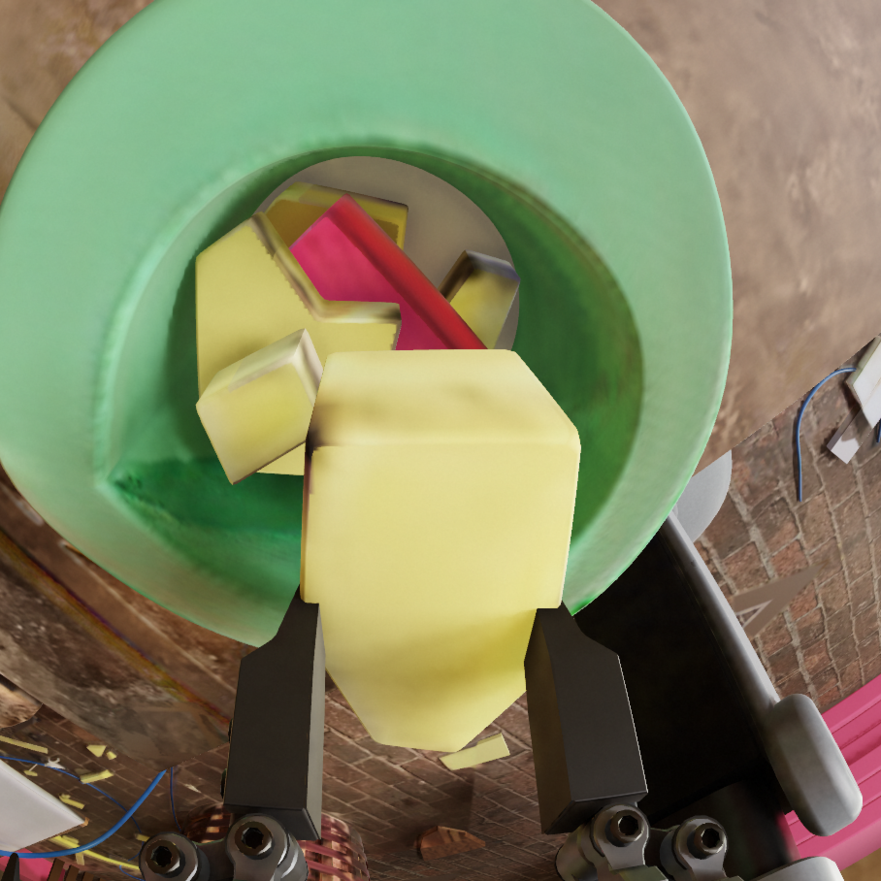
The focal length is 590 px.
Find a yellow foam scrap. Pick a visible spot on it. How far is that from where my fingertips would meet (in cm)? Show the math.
Where the fingertips would meet: pixel (423, 552), depth ~ 12.6 cm
Yellow foam scrap: pixel (450, 475), depth ~ 8.9 cm
Ahead = object depth - fingertip depth = 8.9 - 12.6 = -3.7 cm
Right of the fingertips ~ 0.2 cm
Down from the fingertips ~ -1.7 cm
Straight-line distance = sqrt(ahead**2 + right**2 + down**2) = sqrt((-3.7)**2 + 0.2**2 + (-1.7)**2) = 4.1 cm
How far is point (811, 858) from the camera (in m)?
0.30
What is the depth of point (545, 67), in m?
0.11
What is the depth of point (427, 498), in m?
0.09
